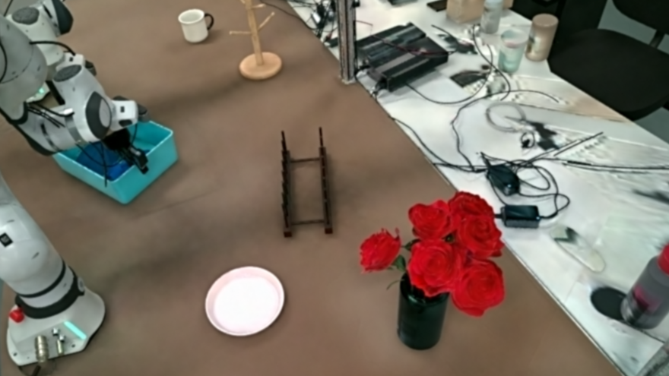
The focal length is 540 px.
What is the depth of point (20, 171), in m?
1.658
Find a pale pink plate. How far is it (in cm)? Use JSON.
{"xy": [235, 297], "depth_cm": 127.4}
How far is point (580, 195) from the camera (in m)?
1.374
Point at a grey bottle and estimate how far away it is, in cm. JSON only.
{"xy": [665, 279], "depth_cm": 100.6}
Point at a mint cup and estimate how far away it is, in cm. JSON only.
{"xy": [513, 39], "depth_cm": 164.6}
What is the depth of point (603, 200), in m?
1.357
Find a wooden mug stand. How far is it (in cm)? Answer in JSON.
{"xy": [255, 66], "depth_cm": 187.2}
